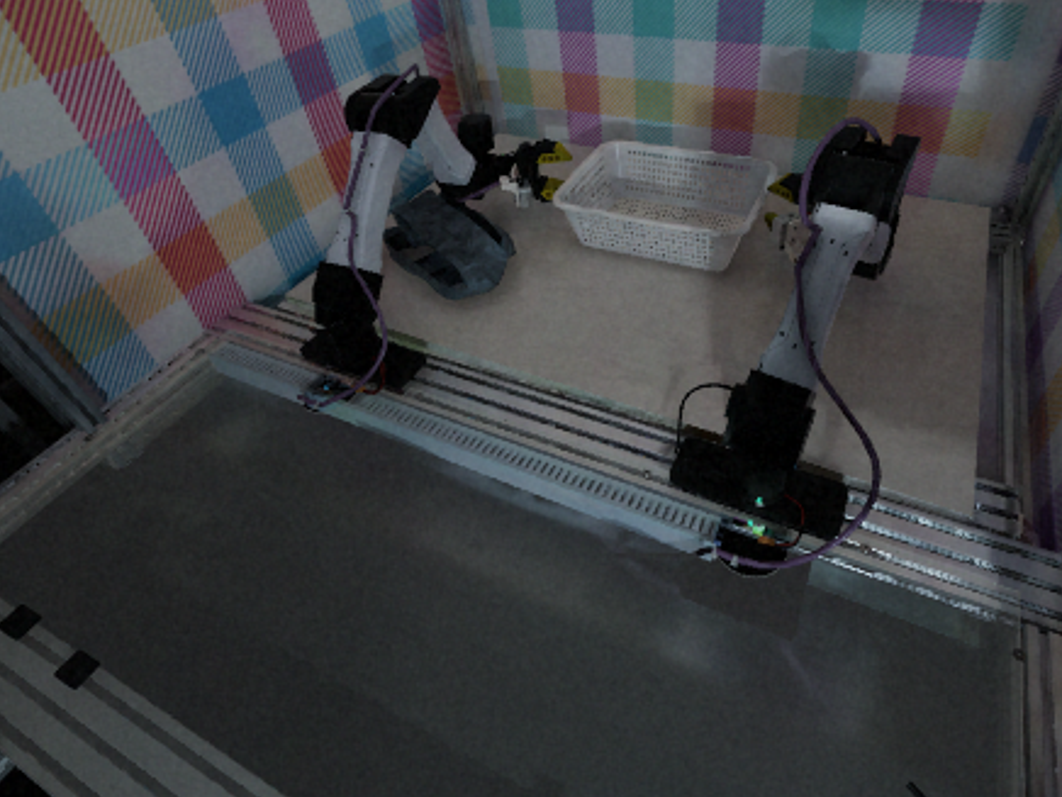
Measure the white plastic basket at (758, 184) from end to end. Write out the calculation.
Actual size: about 35.6 cm
Edges: (560, 185), (757, 218)
Size in the image = sqrt((757 - 560)^2 + (218 - 185)^2) = 200 px
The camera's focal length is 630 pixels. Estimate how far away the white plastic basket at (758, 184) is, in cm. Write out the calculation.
Distance = focal length * actual size / size in the image = 630 * 35.6 / 200 = 112.1 cm
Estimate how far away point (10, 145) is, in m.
0.77
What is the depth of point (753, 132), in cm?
130.4
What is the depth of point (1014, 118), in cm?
109.2
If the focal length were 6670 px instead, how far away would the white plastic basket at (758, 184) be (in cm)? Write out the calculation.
Distance = focal length * actual size / size in the image = 6670 * 35.6 / 200 = 1187.3 cm
